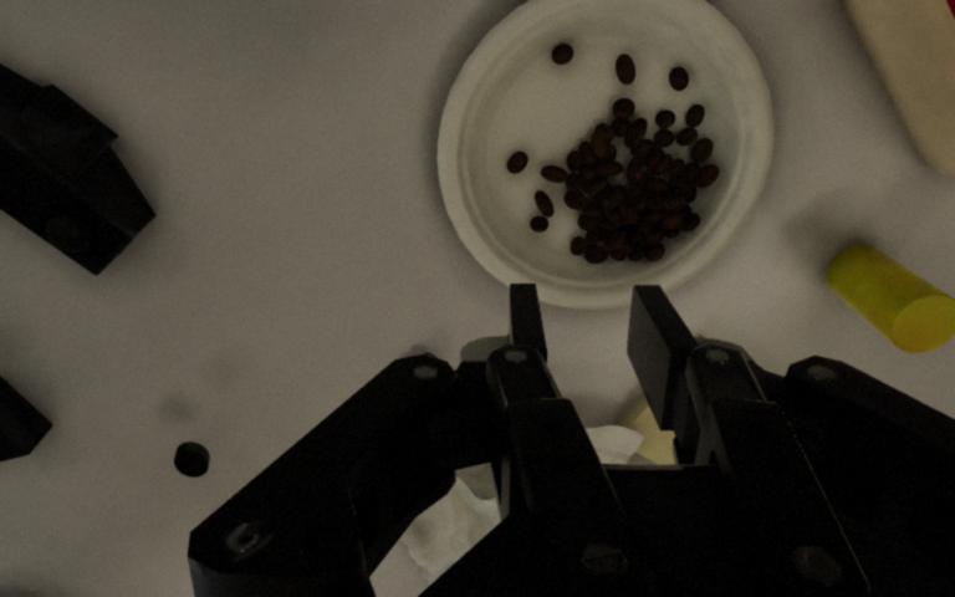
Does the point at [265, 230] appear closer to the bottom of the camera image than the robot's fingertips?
No.
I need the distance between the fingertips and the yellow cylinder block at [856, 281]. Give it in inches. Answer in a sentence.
From the end effector fingertips to the yellow cylinder block at [856, 281] it is 7.9 inches.
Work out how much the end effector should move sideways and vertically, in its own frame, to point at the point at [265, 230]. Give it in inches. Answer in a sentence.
The alignment correction needed for the point at [265, 230] in the gripper frame is 5.4 inches to the left and 1.0 inches down.
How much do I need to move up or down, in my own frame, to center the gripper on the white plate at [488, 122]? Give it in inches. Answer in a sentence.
The TCP, moving up or down in the tool frame to center on the white plate at [488, 122], needs to go 1.1 inches up.
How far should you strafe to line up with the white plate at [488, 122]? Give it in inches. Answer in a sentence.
Centering the tool tip on the white plate at [488, 122] calls for a sideways translation of 1.0 inches to the left.
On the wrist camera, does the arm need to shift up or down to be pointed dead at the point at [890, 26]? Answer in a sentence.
In this camera frame, the fingers aim at the point at [890, 26] once they move up.
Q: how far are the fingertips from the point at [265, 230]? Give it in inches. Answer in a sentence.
From the fingertips, the distance to the point at [265, 230] comes to 8.0 inches.
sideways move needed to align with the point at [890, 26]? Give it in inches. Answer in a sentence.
The lateral shift required before the jaws line up with the point at [890, 26] is 5.2 inches to the right.
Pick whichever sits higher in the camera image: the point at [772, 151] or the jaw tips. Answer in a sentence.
The point at [772, 151] is higher in the camera image.
